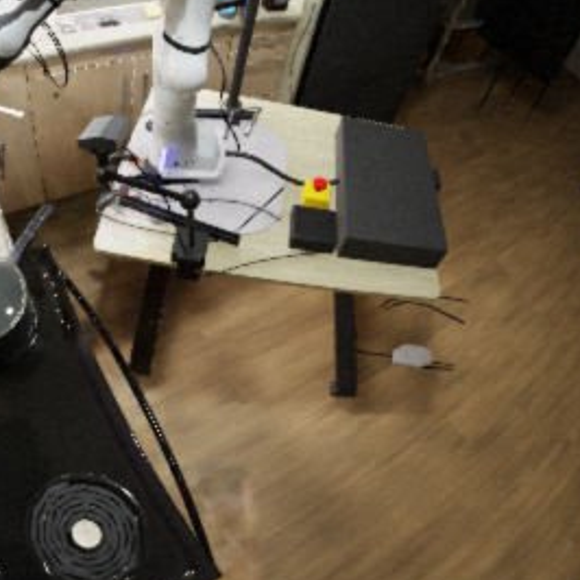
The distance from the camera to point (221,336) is 2.06 meters.
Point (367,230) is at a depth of 1.30 meters.
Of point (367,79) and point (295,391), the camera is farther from point (367,79).
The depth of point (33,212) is 2.15 meters.
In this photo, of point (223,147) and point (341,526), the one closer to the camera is point (223,147).
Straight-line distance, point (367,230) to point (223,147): 0.47 meters.
